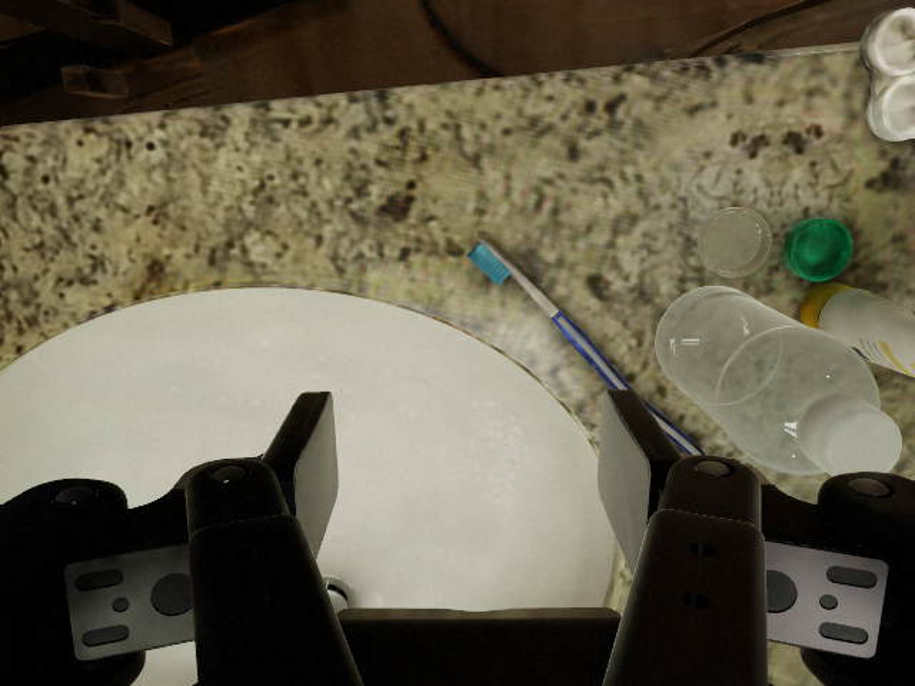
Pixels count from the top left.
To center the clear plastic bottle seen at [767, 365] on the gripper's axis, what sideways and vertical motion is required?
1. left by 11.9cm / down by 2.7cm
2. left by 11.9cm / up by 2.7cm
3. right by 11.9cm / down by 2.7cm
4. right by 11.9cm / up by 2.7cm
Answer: 3
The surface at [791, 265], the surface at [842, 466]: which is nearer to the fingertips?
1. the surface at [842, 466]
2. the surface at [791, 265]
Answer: 1
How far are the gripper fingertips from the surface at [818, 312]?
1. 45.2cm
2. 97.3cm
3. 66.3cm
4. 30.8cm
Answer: 4
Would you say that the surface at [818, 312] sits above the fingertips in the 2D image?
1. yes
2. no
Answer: 1
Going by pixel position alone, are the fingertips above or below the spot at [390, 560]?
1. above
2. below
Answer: 1
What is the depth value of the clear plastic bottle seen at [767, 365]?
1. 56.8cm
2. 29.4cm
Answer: 2
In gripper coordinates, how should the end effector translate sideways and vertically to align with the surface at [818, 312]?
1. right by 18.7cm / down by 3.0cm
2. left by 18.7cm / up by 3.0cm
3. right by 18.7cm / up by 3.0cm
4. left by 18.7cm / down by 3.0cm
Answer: 1
